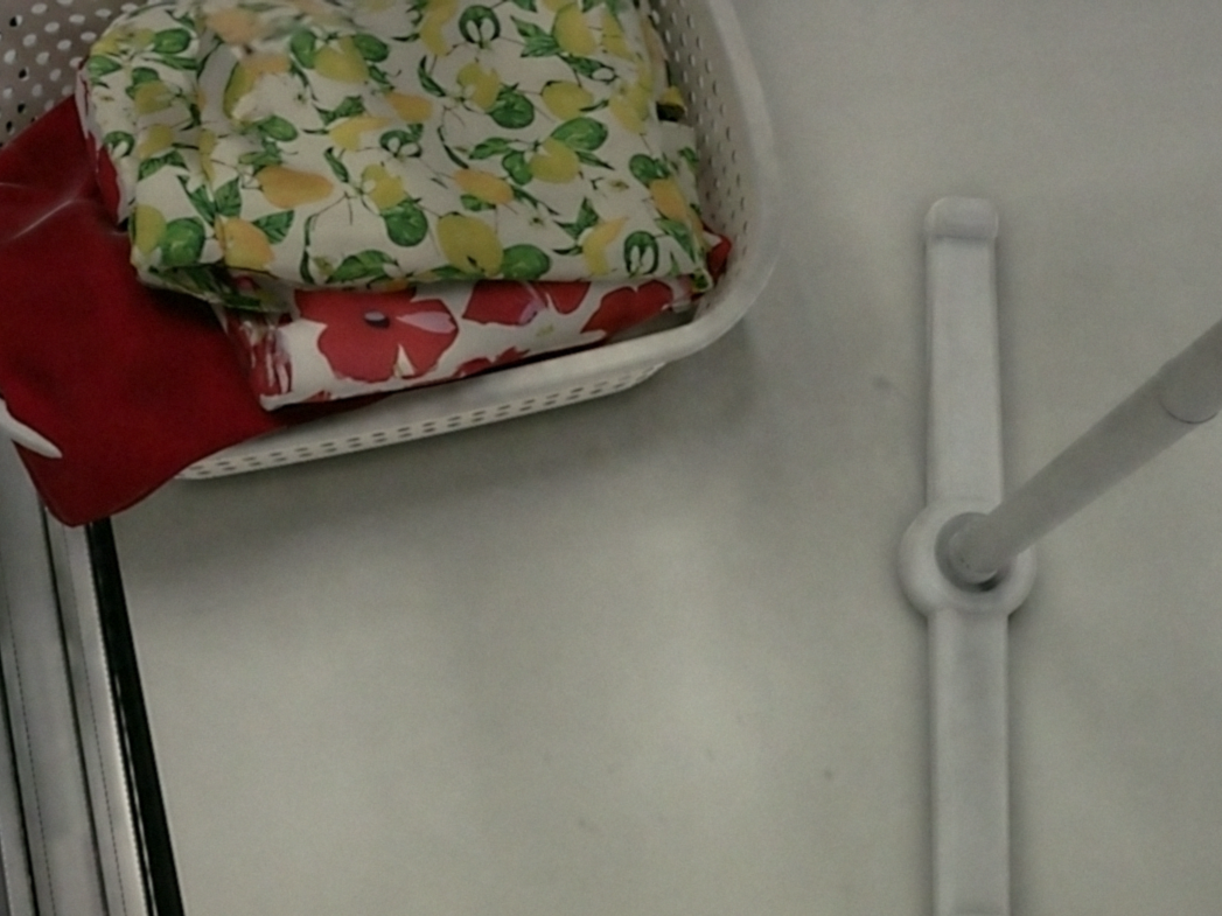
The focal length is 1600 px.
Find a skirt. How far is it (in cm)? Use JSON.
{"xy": [306, 128], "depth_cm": 64.9}
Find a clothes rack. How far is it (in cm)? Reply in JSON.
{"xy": [993, 572], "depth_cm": 72.1}
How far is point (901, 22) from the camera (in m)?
0.828
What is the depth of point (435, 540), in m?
0.731
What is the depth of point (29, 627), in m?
0.750
